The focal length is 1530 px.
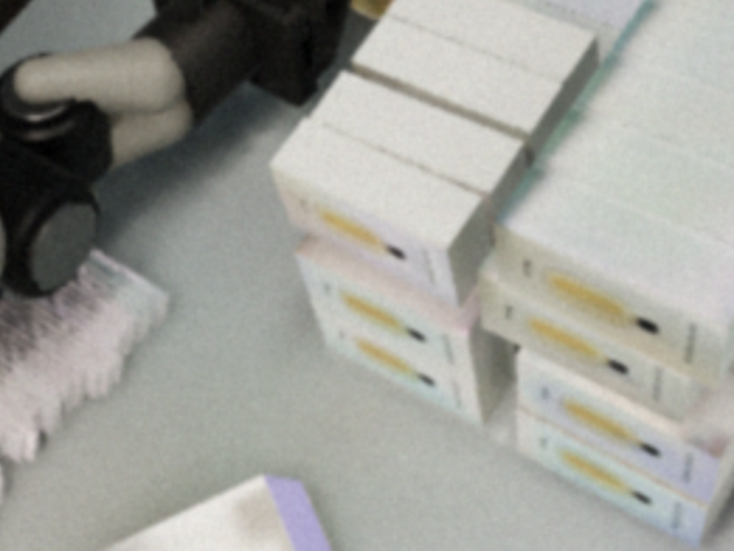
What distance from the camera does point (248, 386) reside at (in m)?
0.788

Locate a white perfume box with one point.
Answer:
(223, 546)

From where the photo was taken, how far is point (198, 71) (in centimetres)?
74.8

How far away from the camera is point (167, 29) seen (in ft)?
2.465

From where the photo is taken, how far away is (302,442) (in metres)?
0.769

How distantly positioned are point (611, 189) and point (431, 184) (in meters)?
0.096

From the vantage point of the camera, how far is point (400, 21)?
69.5 cm

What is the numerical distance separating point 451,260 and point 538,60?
9.9cm

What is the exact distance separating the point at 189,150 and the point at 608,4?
0.254m

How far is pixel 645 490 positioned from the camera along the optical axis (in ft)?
2.284

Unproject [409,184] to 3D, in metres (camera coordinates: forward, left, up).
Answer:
(0.649, -0.017, 0.038)

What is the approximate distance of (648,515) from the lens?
2.361 ft

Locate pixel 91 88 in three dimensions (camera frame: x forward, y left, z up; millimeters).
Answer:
(730, 133, 90)

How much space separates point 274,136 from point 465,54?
8.22 inches

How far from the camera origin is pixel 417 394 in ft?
2.537
